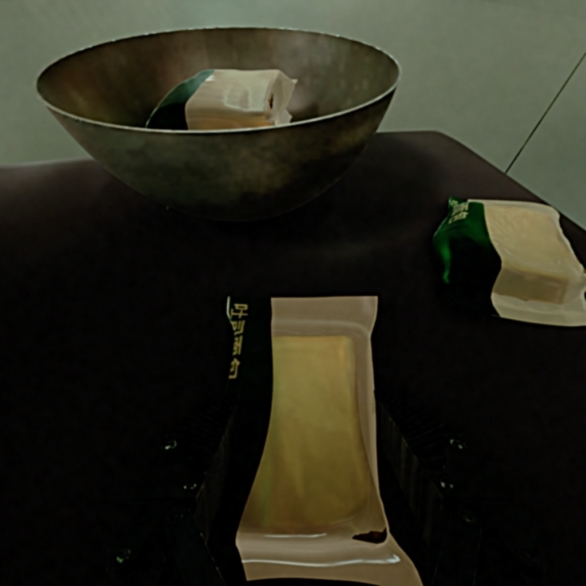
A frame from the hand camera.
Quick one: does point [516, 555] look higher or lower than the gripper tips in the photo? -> Point [516, 555] is lower in the photo.
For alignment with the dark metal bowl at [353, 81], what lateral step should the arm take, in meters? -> 0.057 meters to the right.
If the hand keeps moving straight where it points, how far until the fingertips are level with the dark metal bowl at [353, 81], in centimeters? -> Close to 15.7 centimeters.
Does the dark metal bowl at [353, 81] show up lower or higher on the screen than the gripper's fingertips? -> In the photo, the dark metal bowl at [353, 81] appears higher than the gripper's fingertips.
